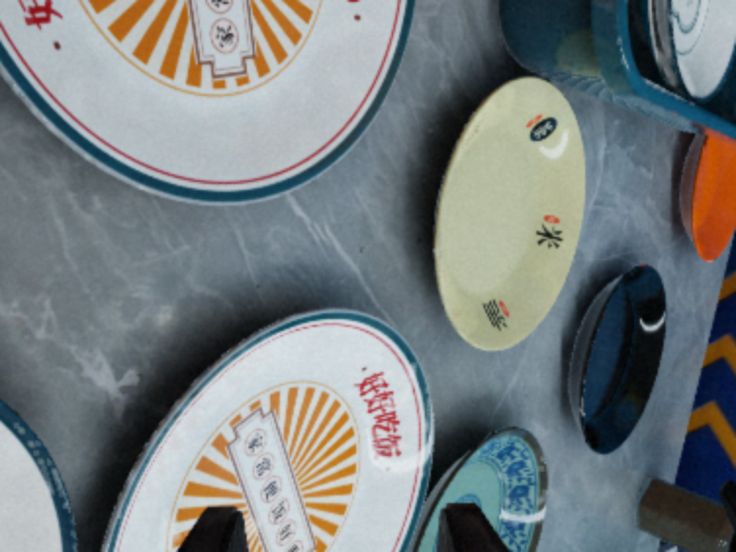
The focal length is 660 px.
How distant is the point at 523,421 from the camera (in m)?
0.465

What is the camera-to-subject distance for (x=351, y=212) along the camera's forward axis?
29.8cm

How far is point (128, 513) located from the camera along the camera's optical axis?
0.219 meters

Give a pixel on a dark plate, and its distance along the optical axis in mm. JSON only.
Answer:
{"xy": [607, 365], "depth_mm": 540}

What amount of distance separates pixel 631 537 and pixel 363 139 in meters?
0.569

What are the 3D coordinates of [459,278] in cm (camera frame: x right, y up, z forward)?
(4.9, -0.1, 36.1)

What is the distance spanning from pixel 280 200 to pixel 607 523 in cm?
50.9

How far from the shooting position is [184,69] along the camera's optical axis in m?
0.215

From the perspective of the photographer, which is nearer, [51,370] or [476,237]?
[51,370]

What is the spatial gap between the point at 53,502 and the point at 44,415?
0.029 m

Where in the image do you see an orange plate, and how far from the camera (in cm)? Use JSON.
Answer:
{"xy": [705, 206], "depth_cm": 64.5}

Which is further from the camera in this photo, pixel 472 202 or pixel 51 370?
pixel 472 202

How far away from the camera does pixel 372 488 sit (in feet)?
1.106

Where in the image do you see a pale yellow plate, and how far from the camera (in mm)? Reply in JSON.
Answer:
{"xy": [494, 259], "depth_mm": 384}

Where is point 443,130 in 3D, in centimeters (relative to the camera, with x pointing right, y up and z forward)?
(3.8, 7.4, 33.6)

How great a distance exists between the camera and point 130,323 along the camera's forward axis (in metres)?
0.228

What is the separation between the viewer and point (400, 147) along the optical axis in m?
0.314

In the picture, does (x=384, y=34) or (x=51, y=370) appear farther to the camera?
(x=384, y=34)

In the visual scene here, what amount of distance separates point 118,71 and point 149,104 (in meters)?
0.014

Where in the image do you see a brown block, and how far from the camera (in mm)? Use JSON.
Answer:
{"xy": [688, 529], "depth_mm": 641}

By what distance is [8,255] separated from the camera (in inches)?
7.60
